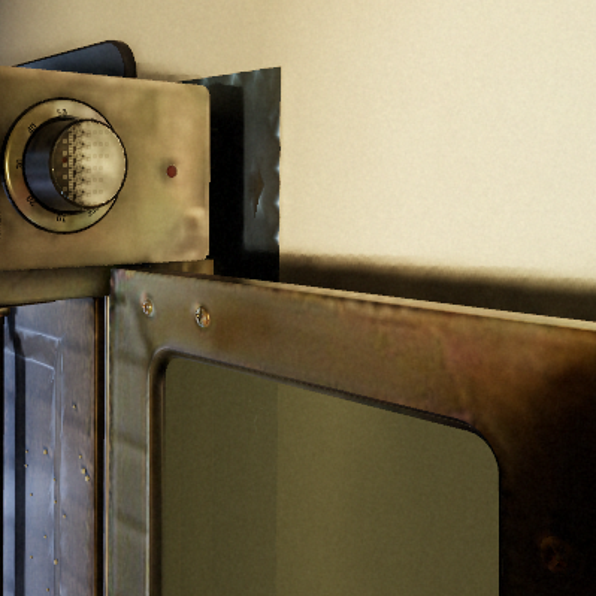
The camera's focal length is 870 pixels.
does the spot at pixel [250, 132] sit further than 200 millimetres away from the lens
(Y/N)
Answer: Y
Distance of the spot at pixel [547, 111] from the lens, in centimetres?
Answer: 26.0 centimetres
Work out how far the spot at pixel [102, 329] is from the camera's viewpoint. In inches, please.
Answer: 12.7 inches
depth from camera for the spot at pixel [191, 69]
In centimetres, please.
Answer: 38.8 centimetres
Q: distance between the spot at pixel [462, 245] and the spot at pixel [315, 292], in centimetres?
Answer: 6.7 centimetres
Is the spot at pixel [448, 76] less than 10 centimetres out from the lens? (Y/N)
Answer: N
